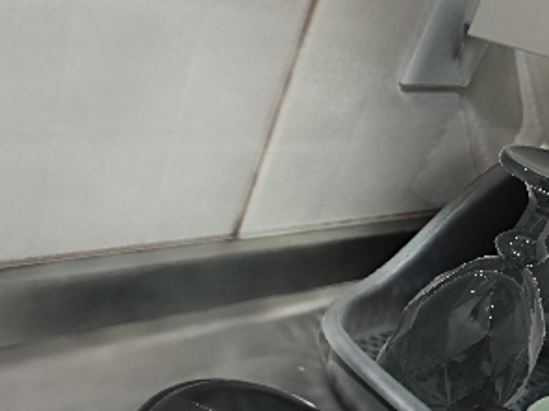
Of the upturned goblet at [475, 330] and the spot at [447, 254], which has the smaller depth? The upturned goblet at [475, 330].
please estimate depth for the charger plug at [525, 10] 0.442 m.
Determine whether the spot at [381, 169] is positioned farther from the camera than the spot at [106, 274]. Yep.
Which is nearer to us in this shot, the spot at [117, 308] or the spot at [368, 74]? The spot at [117, 308].
